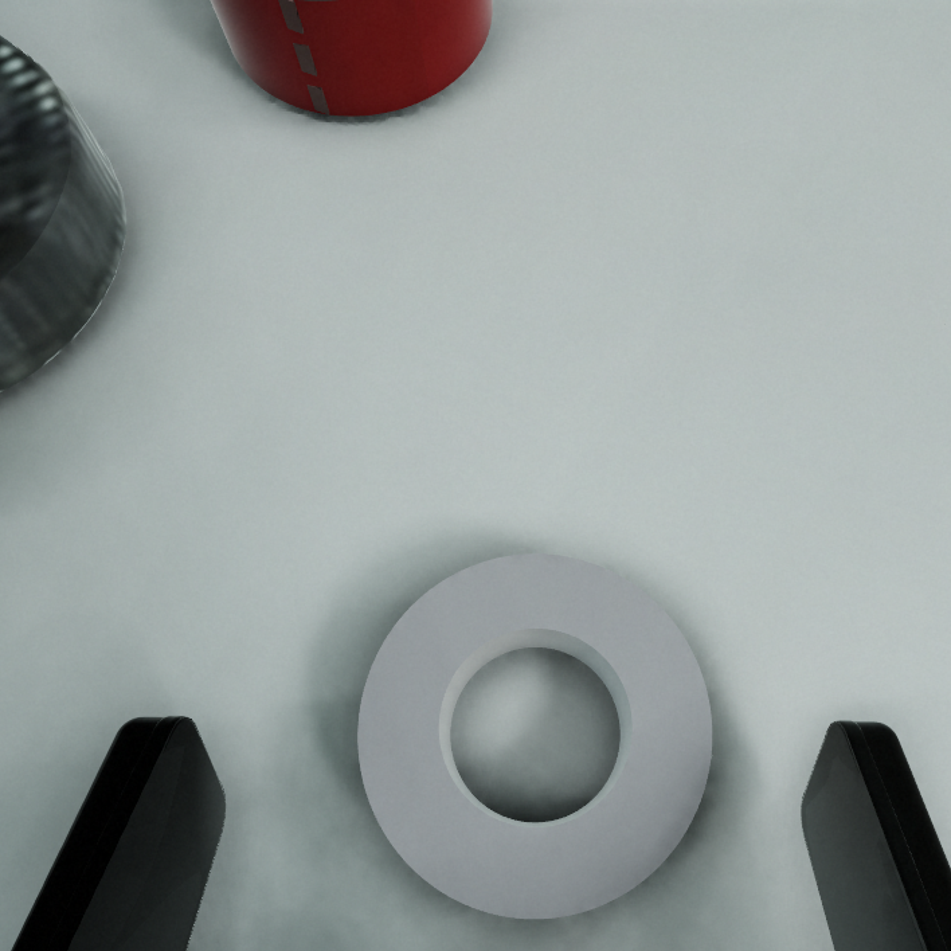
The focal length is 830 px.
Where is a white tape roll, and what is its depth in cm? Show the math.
Pixel: (629, 816)
Edges: (407, 863), (662, 609)
Size in the image = √((662 - 407)² + (863 - 609)²) = 360 px
Physical size ≈ 4.6 cm
Depth = focal length × physical size / size in the image = 830 × 4.6 / 360 = 10.6 cm
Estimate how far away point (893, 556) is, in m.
0.134
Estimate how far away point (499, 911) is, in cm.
10.1
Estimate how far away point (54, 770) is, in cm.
12.2
